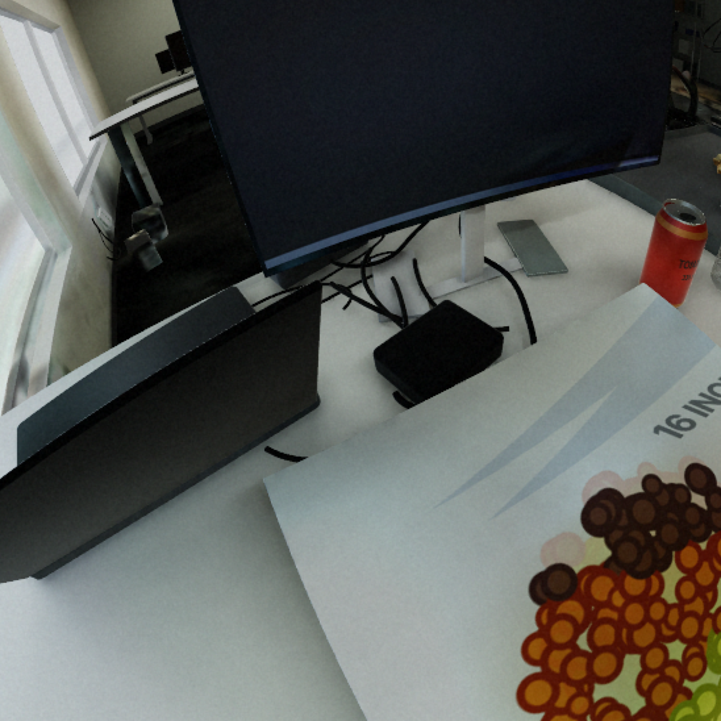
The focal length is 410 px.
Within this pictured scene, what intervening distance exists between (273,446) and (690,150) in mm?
1147

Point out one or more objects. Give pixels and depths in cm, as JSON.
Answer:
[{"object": "red soda can", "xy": [665, 275], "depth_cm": 37.2}, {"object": "open laptop", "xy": [224, 359], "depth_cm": 17.7}]

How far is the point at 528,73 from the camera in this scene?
0.307 meters

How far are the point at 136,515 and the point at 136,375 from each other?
0.589 feet

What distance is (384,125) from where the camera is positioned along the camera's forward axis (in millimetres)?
307

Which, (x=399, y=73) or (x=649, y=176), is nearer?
(x=399, y=73)

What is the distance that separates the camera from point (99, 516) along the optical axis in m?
0.263

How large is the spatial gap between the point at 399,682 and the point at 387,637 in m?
0.029

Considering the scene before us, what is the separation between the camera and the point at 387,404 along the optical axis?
38.5 cm

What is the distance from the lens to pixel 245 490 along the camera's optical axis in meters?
0.347

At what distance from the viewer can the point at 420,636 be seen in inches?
7.85

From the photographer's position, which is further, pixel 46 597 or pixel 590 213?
pixel 590 213

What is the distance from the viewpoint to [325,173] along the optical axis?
318mm

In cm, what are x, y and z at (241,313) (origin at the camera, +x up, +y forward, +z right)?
(5.6, 48.0, -14.3)

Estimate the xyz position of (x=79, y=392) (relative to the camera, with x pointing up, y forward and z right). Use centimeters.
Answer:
(-4.0, 44.4, -35.9)

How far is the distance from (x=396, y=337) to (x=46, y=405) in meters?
0.464

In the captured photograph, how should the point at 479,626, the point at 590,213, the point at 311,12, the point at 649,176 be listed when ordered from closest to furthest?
the point at 479,626 < the point at 311,12 < the point at 590,213 < the point at 649,176

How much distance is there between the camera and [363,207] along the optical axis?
35.2cm
